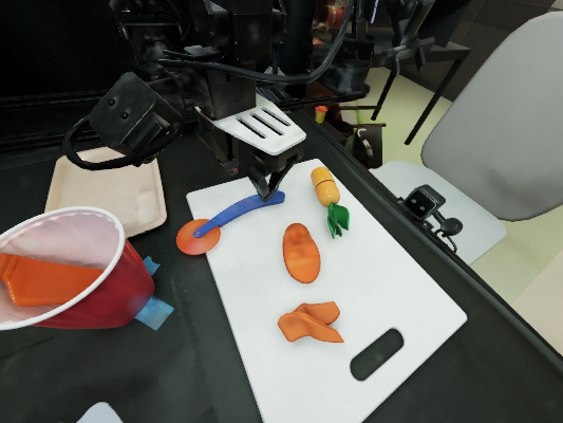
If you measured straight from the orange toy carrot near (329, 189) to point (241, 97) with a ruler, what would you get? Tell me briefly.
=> About 19.8 centimeters apart.
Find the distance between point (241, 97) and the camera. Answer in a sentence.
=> That's 18.2 centimeters.
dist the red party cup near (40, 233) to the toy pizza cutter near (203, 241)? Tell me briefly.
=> About 14.8 centimeters.
